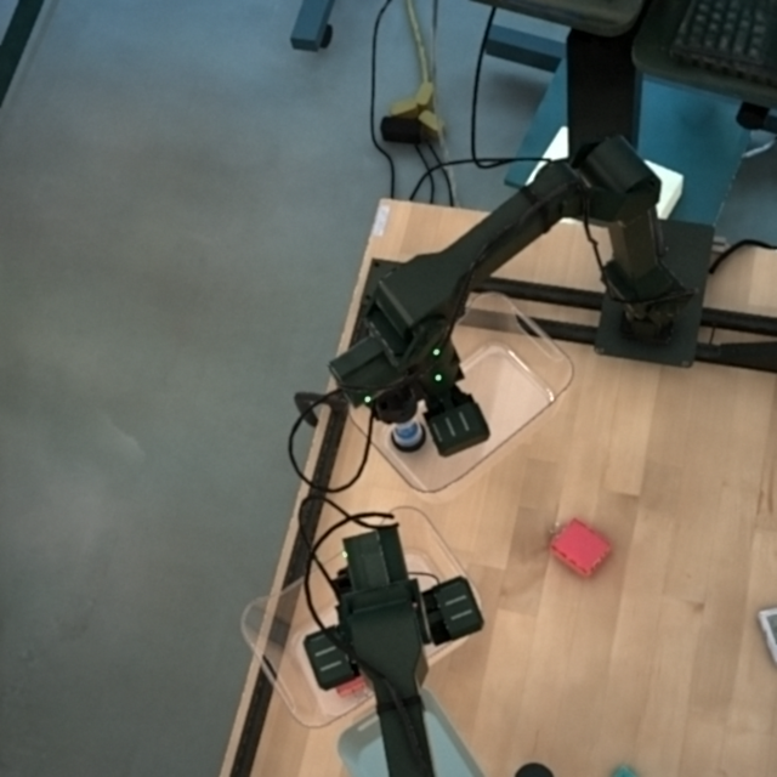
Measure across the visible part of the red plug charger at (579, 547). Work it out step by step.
Real size ≈ 5.8 cm
Opposite edges: (560, 532), (599, 562)
Apparent size = √((599 − 560)² + (562 − 532)²) = 49 px
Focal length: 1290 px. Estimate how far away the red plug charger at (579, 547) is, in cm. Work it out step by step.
Depth = focal length × real size / apparent size = 1290 × 5.8 / 49 = 152.7 cm
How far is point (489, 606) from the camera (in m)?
1.567
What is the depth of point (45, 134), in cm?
293.6
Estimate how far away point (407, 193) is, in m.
2.740
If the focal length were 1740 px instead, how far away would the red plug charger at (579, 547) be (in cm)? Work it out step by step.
Depth = focal length × real size / apparent size = 1740 × 5.8 / 49 = 206.0 cm
